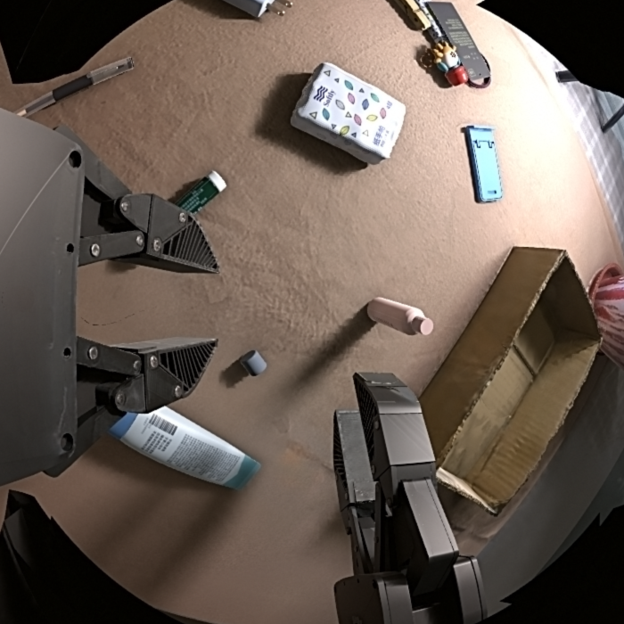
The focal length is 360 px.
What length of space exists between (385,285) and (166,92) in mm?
241

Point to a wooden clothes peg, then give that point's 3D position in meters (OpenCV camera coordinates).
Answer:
(406, 5), at (0.085, -0.299, 0.248)

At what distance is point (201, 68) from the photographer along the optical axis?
219 millimetres

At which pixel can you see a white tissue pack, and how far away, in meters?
[377,120], 0.245 meters

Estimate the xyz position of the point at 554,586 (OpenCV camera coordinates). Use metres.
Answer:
(0.010, 0.012, 0.010)

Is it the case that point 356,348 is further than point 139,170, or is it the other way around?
point 356,348

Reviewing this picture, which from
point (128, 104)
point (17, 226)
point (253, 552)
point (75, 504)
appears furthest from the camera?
point (253, 552)

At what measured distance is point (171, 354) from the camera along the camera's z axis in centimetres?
14.5

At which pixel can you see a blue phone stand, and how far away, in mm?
(477, 141), 304 mm

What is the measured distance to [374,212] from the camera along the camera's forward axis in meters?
0.289

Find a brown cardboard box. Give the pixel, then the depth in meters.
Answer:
(552, 344), 0.405 meters

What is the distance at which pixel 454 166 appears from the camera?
0.307m

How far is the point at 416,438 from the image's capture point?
0.546ft

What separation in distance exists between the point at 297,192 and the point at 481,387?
0.225m

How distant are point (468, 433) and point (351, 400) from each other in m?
0.173

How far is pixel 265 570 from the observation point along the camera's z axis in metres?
0.324

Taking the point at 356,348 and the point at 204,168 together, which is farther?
the point at 356,348

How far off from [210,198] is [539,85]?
17.17 inches

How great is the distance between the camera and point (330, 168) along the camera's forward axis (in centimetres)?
26.9

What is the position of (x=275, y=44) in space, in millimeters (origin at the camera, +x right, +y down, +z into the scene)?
(-33, -217, 232)

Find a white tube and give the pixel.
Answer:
[169,434]

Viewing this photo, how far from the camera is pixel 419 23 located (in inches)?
10.10
